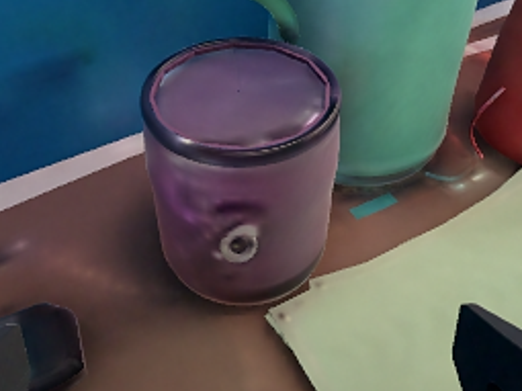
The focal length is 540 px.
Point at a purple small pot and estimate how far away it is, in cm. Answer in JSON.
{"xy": [256, 213], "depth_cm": 17.5}
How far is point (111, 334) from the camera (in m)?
0.208
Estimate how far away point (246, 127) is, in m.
0.173
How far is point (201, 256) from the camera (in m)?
0.196
